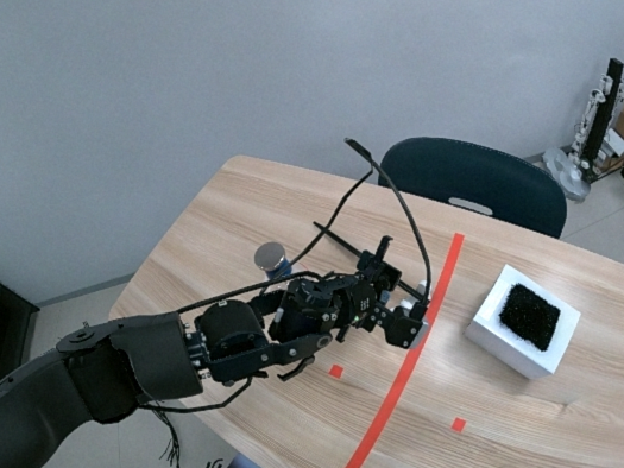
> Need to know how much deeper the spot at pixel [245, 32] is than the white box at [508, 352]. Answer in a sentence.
The spot at pixel [245, 32] sits deeper in the scene than the white box at [508, 352], by 16.3 inches.
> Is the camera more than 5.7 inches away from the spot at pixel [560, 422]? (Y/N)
Y
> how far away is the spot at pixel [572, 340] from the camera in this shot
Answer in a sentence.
The distance from the camera to the spot at pixel [572, 340] is 14.3 inches.
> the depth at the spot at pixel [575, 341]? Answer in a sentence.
From the lens, the spot at pixel [575, 341] is about 14.1 inches away.
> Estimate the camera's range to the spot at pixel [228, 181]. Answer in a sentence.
The range from the camera to the spot at pixel [228, 181] is 31.6 inches.
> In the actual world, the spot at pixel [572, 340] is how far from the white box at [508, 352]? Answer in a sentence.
Measured in 3D, the distance from the spot at pixel [572, 340] to the white box at [508, 352] is 6.4 inches.
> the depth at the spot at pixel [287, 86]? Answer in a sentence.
The z-distance from the camera to the spot at pixel [287, 86] is 37.2 inches.
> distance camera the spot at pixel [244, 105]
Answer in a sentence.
In camera coordinates, the spot at pixel [244, 105] has a depth of 38.3 inches.
